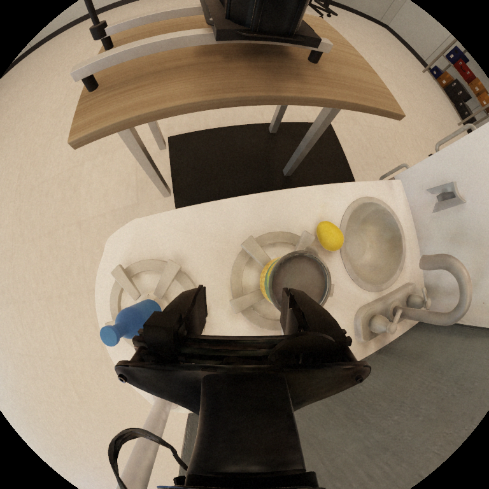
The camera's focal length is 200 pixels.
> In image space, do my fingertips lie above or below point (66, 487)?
above
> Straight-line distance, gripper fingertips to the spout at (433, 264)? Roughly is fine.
approx. 0.24 m
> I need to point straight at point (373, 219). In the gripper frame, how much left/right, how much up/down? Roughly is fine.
right by 0.24 m, then up by 0.04 m
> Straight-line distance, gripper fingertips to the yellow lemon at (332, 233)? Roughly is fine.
approx. 0.17 m
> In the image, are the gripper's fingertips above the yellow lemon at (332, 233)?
no
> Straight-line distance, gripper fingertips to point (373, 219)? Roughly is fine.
approx. 0.33 m
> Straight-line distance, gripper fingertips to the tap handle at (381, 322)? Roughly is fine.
approx. 0.24 m
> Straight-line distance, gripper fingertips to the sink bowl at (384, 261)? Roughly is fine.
approx. 0.33 m
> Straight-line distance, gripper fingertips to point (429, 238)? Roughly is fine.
approx. 0.38 m
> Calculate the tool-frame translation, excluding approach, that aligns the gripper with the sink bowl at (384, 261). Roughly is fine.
right by 0.27 m, then down by 0.04 m
